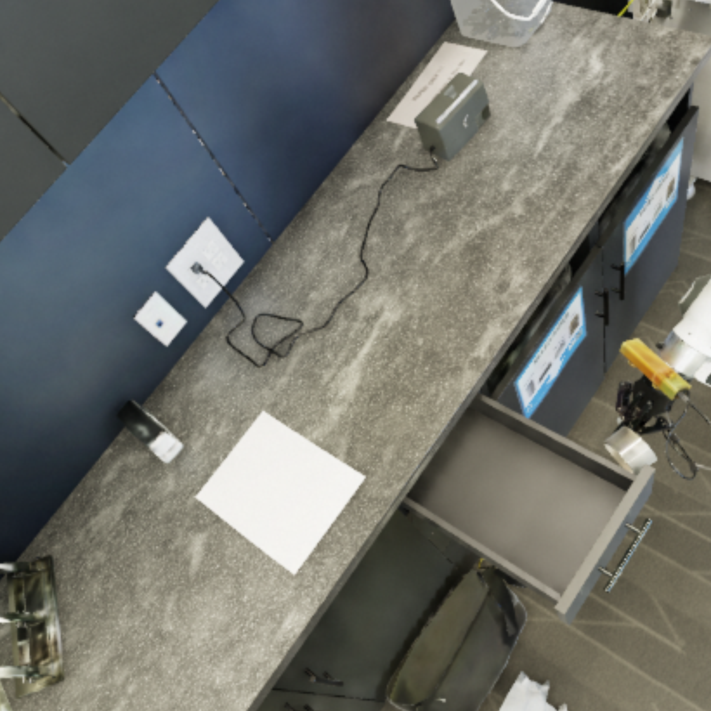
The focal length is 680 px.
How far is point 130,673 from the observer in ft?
4.096

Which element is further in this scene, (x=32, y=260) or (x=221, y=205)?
(x=221, y=205)

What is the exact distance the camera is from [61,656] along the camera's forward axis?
131.0 cm

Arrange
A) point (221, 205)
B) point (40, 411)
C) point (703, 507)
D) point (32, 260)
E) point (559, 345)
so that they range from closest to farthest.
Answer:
1. point (32, 260)
2. point (40, 411)
3. point (221, 205)
4. point (559, 345)
5. point (703, 507)

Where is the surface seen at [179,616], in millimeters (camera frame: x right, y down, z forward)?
(-330, 493, 1272)

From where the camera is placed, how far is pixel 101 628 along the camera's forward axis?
1315 millimetres

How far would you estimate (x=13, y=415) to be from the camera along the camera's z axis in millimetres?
1329

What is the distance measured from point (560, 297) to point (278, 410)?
0.681m

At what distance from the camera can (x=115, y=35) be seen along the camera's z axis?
87.0 centimetres

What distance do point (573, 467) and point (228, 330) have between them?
81.1 centimetres

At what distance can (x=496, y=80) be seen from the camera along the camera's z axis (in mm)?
1673

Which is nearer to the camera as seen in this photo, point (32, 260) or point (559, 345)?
point (32, 260)

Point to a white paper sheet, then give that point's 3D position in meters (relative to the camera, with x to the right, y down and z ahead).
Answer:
(297, 512), at (-0.109, 0.301, 1.291)

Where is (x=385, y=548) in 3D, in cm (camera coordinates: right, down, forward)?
(6.2, 39.2, 134.5)

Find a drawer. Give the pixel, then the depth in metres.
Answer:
(476, 481), 1.365 metres

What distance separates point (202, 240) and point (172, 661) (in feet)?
2.752

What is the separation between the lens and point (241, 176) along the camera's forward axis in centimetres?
151.1

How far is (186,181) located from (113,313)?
0.967ft

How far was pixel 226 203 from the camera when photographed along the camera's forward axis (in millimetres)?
1509
